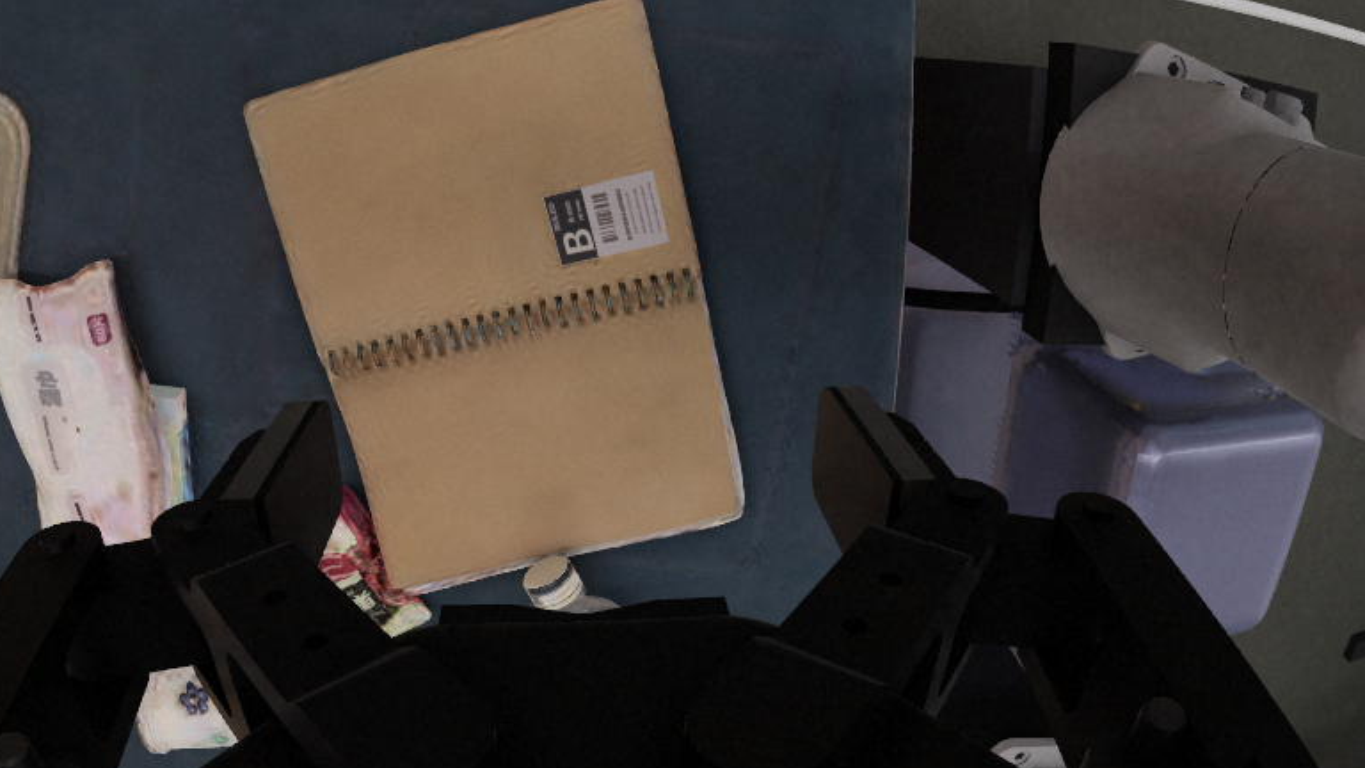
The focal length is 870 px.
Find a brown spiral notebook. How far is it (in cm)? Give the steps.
Location: (473, 171)
Edge pixels: (316, 351), (696, 253)
Size in the image = √((696 − 316)² + (351 − 253)²) = 392 px
True size ≈ 21.1 cm
Distance = focal length × true size / size in the image = 870 × 21.1 / 392 = 46.8 cm
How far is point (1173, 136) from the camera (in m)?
0.337
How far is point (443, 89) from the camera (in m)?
0.414
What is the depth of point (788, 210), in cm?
44.3
